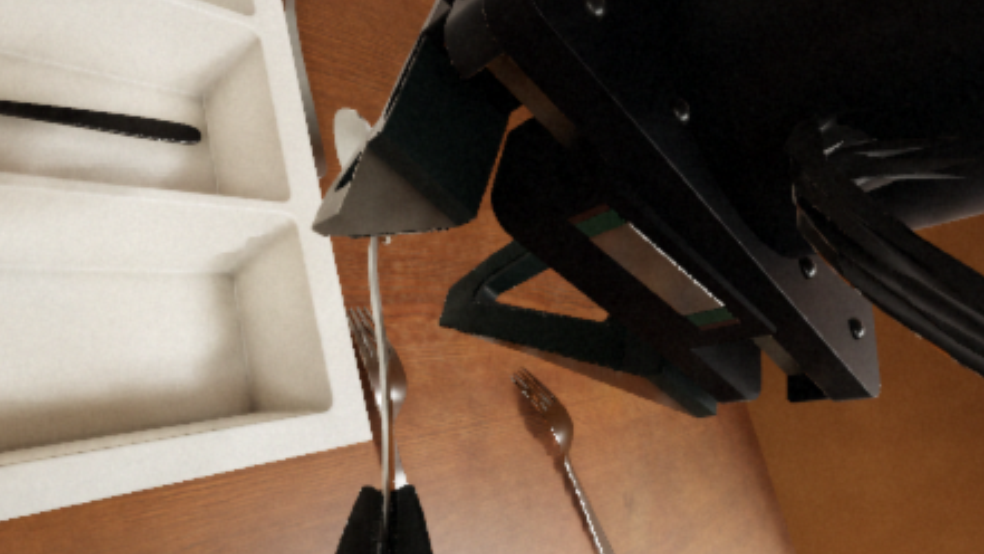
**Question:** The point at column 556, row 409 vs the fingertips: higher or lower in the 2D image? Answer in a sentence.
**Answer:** The point at column 556, row 409 is higher in the 2D image.

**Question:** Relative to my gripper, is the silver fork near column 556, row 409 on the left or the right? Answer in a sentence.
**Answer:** Horizontally, the silver fork near column 556, row 409 is offset from the gripper to the right.

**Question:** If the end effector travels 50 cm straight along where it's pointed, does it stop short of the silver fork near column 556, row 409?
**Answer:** no

